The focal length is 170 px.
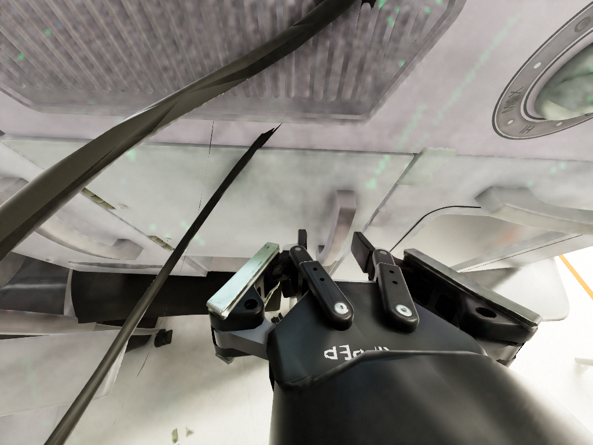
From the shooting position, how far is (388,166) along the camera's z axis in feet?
0.350

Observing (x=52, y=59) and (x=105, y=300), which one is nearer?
(x=52, y=59)

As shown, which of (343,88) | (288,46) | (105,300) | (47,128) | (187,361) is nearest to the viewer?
(288,46)

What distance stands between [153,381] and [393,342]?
3.117 ft

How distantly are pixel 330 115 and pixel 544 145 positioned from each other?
120 millimetres

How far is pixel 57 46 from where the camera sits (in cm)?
6.4

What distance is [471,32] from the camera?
0.198 ft

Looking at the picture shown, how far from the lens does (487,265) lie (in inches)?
9.62

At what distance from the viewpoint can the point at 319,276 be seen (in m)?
0.088

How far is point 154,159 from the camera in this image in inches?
4.20

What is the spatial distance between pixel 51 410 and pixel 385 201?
3.880 feet

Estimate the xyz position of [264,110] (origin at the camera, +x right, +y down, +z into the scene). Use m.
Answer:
(-0.015, -0.053, 0.081)

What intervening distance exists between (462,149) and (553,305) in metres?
0.279

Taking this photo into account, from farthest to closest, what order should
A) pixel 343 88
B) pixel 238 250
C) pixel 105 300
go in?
pixel 105 300, pixel 238 250, pixel 343 88

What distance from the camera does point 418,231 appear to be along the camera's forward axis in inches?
6.86

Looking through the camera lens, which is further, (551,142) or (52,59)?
(551,142)

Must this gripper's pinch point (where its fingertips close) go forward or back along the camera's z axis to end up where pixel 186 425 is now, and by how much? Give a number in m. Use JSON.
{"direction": "forward", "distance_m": 0.399}

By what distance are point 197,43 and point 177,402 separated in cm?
95.2

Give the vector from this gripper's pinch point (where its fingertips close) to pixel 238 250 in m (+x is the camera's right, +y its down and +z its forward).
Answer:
(-0.110, 0.022, 0.060)

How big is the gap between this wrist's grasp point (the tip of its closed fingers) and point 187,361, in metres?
0.837

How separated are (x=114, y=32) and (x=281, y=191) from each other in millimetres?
97

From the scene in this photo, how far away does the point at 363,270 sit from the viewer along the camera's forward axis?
0.456 ft

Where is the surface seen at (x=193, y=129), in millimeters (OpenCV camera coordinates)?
(-56, -51, 93)

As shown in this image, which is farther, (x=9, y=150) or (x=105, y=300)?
(x=105, y=300)

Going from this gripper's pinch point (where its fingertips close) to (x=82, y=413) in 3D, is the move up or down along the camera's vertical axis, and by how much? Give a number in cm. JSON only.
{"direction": "down", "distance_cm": 5.6}

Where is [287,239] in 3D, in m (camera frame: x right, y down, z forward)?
(-0.010, 0.019, 0.198)

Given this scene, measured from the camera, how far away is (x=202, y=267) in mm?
329
